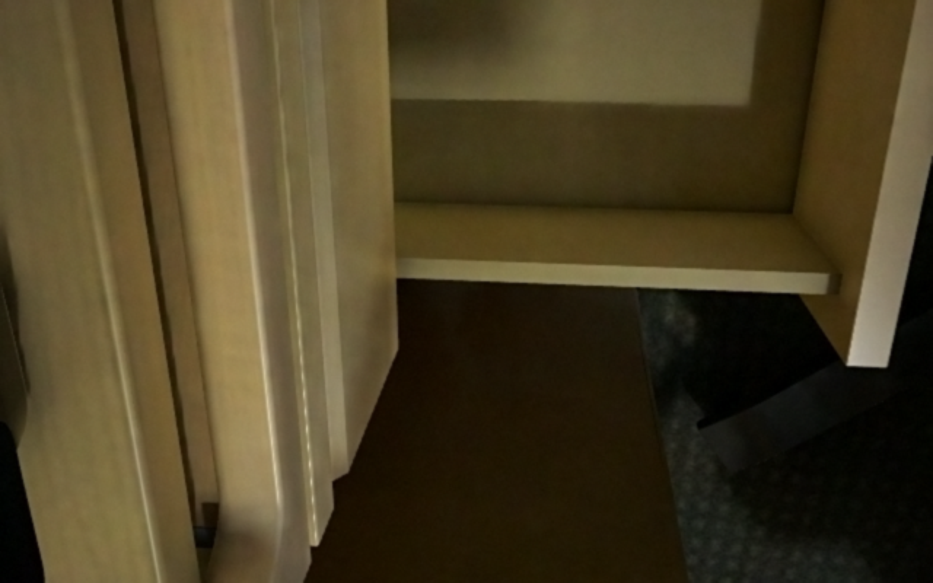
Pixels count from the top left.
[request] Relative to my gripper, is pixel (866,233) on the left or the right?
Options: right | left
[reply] right
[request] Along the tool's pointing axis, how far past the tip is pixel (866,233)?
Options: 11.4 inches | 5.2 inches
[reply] 11.4 inches
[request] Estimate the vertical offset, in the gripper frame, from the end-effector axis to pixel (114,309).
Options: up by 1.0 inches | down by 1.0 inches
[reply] down by 1.0 inches
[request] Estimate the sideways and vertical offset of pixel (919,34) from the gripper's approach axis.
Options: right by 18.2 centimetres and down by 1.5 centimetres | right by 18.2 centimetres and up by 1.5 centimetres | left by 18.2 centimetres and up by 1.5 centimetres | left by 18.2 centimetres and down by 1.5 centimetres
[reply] right by 18.2 centimetres and up by 1.5 centimetres
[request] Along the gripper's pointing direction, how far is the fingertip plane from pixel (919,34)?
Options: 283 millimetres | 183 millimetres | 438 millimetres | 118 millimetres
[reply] 283 millimetres
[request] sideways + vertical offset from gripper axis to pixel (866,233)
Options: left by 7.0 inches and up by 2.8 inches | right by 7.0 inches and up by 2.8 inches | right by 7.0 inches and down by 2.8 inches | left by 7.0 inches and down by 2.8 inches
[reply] right by 7.0 inches and down by 2.8 inches
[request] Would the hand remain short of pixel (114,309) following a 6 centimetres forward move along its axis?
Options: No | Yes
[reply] Yes
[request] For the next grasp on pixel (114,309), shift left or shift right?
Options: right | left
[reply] left
